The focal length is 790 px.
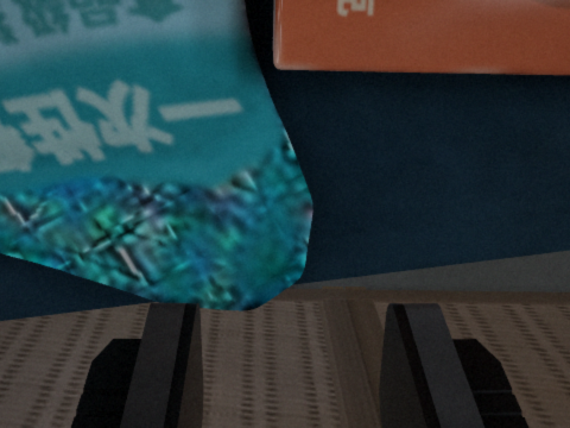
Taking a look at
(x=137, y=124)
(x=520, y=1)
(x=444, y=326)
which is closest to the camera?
(x=444, y=326)

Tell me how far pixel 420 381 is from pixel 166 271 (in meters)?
0.088

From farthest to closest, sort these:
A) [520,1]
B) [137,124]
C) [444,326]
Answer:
[137,124], [520,1], [444,326]

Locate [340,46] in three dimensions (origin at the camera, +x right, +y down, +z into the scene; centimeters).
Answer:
(0.9, -2.9, 13.5)

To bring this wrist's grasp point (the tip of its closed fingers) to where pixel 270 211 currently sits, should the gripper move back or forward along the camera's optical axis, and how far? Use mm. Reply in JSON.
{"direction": "forward", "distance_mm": 59}

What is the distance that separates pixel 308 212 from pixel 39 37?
66mm

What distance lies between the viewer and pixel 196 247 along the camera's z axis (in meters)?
0.173

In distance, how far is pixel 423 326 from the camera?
0.352ft

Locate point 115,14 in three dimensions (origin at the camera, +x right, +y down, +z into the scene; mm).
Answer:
(-31, -36, 143)

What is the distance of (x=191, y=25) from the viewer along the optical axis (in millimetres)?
151

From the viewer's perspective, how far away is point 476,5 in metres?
0.134

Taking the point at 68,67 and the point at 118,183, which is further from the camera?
the point at 118,183

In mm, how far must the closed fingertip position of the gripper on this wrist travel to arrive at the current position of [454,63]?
62

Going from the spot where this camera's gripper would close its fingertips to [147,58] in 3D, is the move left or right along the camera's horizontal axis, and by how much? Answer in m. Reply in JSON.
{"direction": "left", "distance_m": 0.027}

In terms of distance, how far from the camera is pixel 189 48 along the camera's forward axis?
152 millimetres

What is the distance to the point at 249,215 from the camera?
17.2cm

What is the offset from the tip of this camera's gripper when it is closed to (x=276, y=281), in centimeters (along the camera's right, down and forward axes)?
(-0.3, -0.9, 6.2)

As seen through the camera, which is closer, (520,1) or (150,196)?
(520,1)

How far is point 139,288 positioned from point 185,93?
46 mm

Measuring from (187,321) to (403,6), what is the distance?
6.5 cm

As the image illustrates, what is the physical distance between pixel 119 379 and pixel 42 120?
2.84 inches

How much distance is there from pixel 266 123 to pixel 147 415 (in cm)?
8.8

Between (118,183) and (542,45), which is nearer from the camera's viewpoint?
(542,45)

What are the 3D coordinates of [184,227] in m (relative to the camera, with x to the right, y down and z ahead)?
(-0.022, 0.003, 0.172)

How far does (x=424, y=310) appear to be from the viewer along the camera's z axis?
11.0cm

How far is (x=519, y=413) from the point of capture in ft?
0.325

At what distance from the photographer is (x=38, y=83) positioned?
0.149 m
